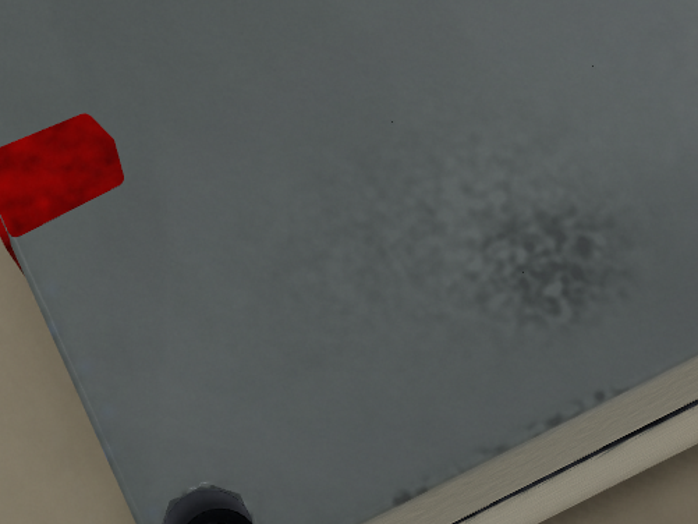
Q: How far off is the grey lid at (x=294, y=195) from whoever took this picture in cm? Just the number.
A: 14.0
Q: Where along the depth axis is the spot at pixel (x=421, y=393), counting from the camera in cm? Just the number.
A: 13.2
Q: Length of the straight line joining the grey lid at (x=294, y=195) and the spot at pixel (x=457, y=110) in cm? Just the number.
A: 1.8
Q: How far is the spot at pixel (x=457, y=110) from where the picture was taken in cm? Just the number.
A: 14.2
Q: Depth ordering question: the spot at pixel (x=130, y=422) in front of the spot at pixel (x=46, y=485) relative to the camera? Answer yes or no.
A: yes
Q: From the camera's viewpoint, is the spot at pixel (x=290, y=112) closer in than the spot at pixel (x=41, y=485)? Answer yes or no.
A: yes
Q: At what distance from the camera does the spot at pixel (x=684, y=425) appear in cm? Just the number.
A: 16.5
